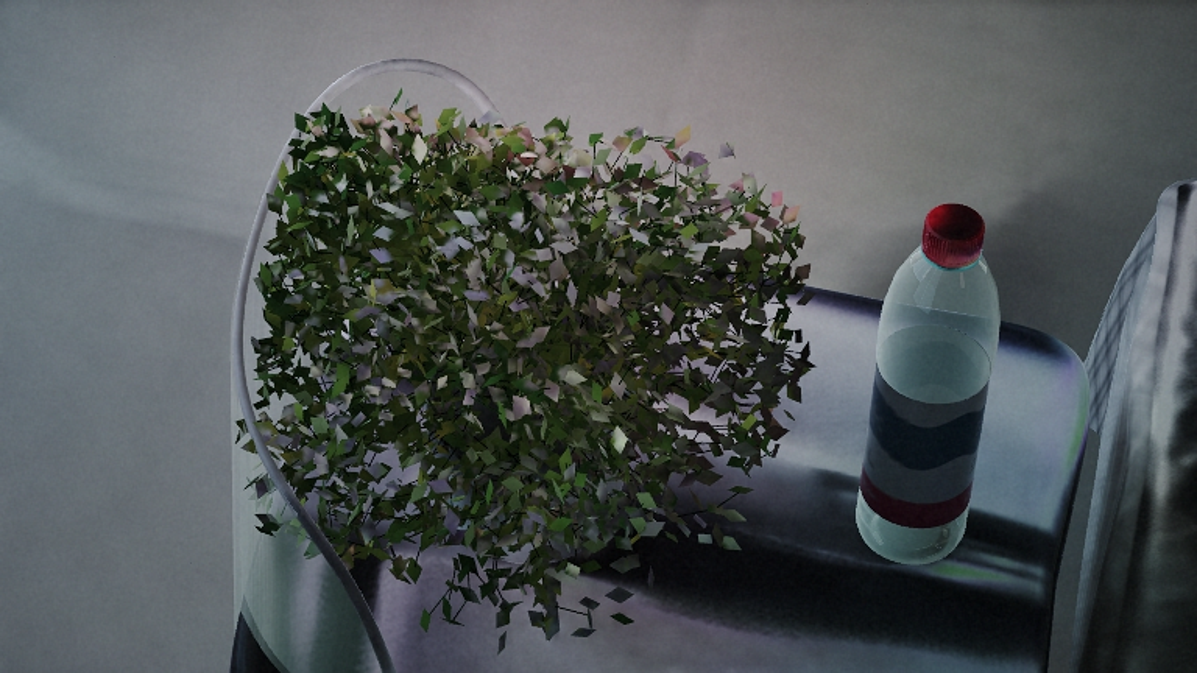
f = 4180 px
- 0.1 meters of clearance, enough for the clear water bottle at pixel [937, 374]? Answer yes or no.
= Yes
